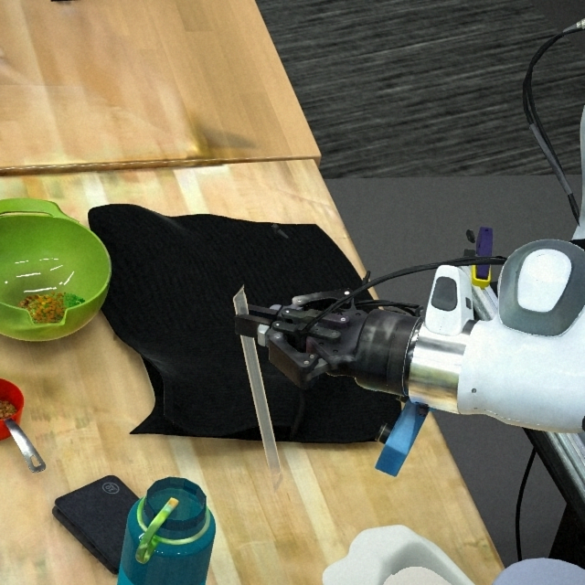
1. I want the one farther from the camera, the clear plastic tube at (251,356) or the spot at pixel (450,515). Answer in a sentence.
Ranking the clear plastic tube at (251,356) and the spot at pixel (450,515) by depth, the farther comes out as the spot at pixel (450,515).
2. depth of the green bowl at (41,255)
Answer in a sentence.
The green bowl at (41,255) lies at roughly 2.56 m from the camera.
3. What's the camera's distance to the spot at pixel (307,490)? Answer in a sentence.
The spot at pixel (307,490) has a depth from the camera of 2.38 m.
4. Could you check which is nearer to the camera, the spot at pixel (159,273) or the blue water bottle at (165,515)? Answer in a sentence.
Between the spot at pixel (159,273) and the blue water bottle at (165,515), the one more in the foreground is the blue water bottle at (165,515).
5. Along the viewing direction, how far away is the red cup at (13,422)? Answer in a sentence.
Along the camera's viewing axis, the red cup at (13,422) is 2.33 m out.
